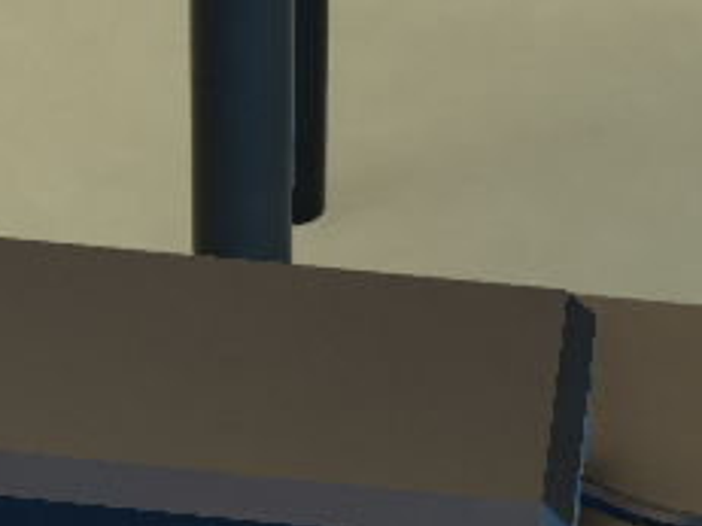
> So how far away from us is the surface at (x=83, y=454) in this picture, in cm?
62 cm
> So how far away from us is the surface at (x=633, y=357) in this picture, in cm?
70 cm
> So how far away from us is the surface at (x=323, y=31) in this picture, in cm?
181 cm
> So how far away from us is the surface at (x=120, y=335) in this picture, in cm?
65 cm
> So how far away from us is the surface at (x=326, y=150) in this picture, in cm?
186 cm
